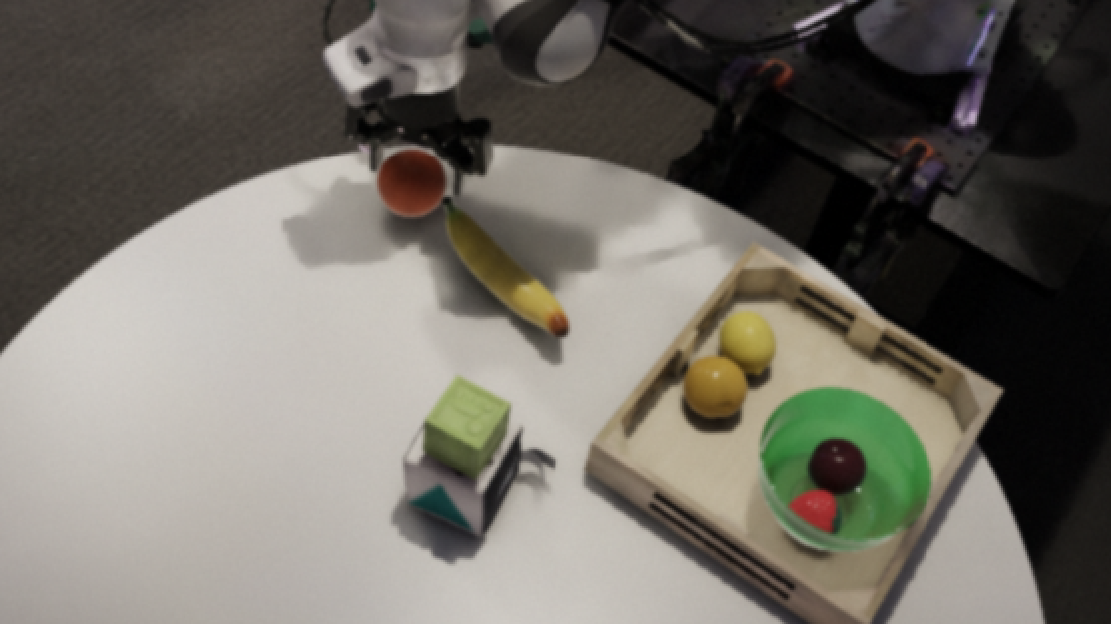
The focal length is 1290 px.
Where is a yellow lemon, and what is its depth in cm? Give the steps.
Position in the image: (746, 327)
Opposite edges: (726, 319), (769, 362)
Size in the image = √((769 − 726)² + (362 − 319)²) = 61 px
Real size ≈ 5.9 cm
Distance = focal length × real size ÷ size in the image = 1290 × 5.9 ÷ 61 = 124.8 cm
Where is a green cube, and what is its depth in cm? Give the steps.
Position in the image: (457, 421)
Opposite edges: (444, 462), (486, 389)
Size in the image = √((486 − 444)² + (462 − 389)²) = 84 px
Real size ≈ 7.4 cm
Distance = focal length × real size ÷ size in the image = 1290 × 7.4 ÷ 84 = 113.6 cm
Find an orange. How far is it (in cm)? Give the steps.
Position in the image: (407, 182)
Opposite edges: (377, 183), (446, 183)
Size in the image = 446 − 377 = 69 px
Real size ≈ 7.0 cm
Distance = focal length × real size ÷ size in the image = 1290 × 7.0 ÷ 69 = 130.9 cm
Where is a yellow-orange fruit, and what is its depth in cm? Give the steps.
Position in the image: (719, 387)
Opposite edges: (684, 385), (747, 385)
Size in the image = 747 − 684 = 63 px
Real size ≈ 5.9 cm
Distance = focal length × real size ÷ size in the image = 1290 × 5.9 ÷ 63 = 120.8 cm
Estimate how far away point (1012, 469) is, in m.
2.118
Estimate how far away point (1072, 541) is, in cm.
204.9
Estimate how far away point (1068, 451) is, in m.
2.151
